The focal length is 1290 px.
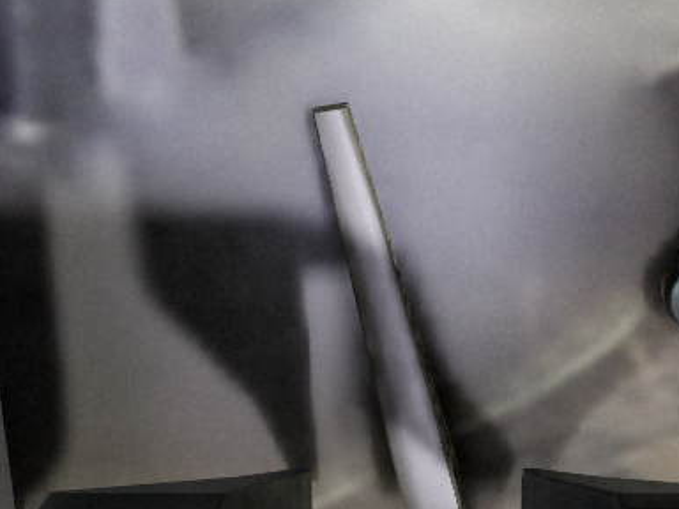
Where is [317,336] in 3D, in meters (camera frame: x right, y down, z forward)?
(-0.003, 0.012, 0.195)

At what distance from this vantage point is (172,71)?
0.562ft

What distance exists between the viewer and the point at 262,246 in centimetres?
18.6

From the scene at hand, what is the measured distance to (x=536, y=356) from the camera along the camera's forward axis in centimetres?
19.4

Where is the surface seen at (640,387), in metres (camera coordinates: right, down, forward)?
(0.047, 0.021, 0.197)

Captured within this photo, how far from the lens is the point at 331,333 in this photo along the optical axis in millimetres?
194

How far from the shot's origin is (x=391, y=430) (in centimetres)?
19.7

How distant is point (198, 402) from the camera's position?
203 mm

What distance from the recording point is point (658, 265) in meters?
0.18

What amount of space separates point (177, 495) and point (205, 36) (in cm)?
6.5

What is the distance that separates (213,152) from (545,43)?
0.155 feet

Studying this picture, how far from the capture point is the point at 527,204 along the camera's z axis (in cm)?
18.0
